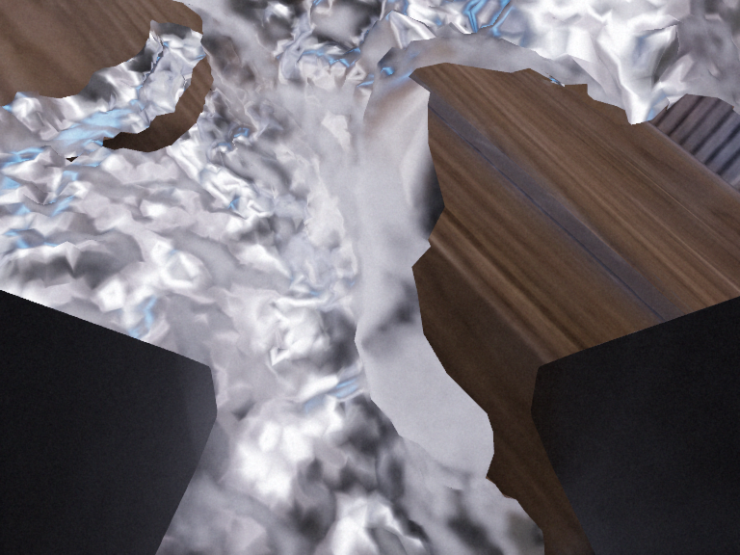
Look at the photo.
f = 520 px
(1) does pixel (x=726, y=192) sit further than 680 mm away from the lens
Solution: No
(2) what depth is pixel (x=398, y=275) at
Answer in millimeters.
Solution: 75 mm
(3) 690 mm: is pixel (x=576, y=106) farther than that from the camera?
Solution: No
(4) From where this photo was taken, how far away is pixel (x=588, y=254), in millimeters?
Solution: 247 mm
